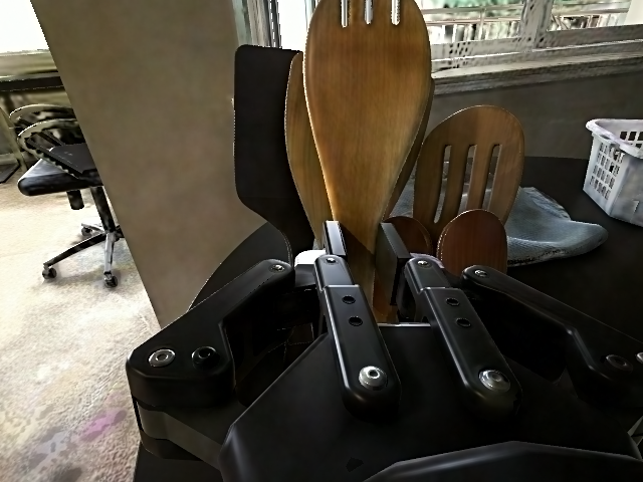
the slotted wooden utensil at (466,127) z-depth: 21.0 centimetres.
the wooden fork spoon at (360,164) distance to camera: 16.5 centimetres.
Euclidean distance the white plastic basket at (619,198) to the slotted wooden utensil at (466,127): 50.6 centimetres.
